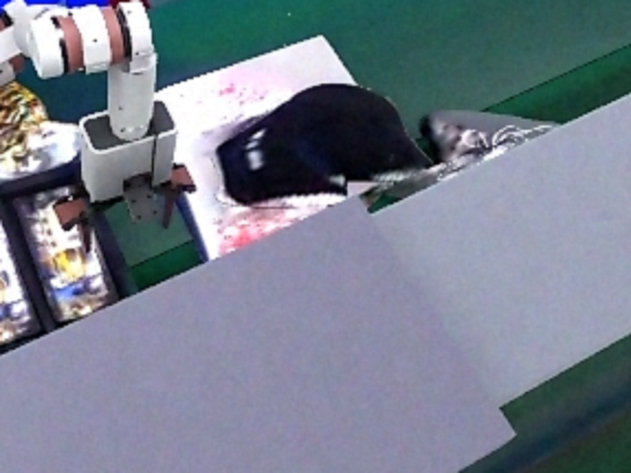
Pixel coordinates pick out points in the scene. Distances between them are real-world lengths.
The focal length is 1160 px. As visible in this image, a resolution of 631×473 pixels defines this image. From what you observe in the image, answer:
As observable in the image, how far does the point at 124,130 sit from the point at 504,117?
63.2 cm

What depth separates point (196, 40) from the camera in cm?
149.8

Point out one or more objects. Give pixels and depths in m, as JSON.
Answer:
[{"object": "black cloth", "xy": [295, 146], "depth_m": 1.416}]

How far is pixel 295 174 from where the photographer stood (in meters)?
1.41

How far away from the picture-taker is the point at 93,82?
4.699 feet

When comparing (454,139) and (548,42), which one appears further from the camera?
(548,42)

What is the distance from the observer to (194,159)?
1412 mm

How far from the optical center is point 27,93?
1396mm

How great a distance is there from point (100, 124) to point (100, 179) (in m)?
0.05

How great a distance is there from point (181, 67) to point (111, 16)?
542 millimetres

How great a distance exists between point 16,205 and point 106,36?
16.30 inches

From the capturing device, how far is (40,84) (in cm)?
141.3

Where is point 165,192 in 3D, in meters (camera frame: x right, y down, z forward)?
(-0.150, -0.044, 1.162)

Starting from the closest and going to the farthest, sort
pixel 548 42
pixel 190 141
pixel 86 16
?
1. pixel 86 16
2. pixel 190 141
3. pixel 548 42

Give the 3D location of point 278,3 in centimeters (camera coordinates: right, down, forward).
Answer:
(-5.0, -30.5, 155.6)

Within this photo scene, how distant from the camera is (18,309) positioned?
1.23 m

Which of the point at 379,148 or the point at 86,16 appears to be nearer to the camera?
the point at 86,16

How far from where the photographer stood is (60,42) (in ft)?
3.00
